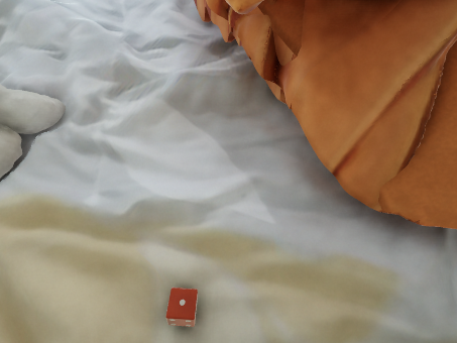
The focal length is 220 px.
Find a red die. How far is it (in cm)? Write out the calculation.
Pixel: (183, 310)
Opposite edges: (167, 305), (196, 308)
Span in the image = √((196 - 167)² + (308 - 305)²) = 29 px
Real span ≈ 1.6 cm
Depth = focal length · real span / span in the image = 220 · 1.6 / 29 = 12.1 cm
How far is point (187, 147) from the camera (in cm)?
21.2
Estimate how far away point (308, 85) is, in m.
0.15
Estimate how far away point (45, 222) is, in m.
0.15
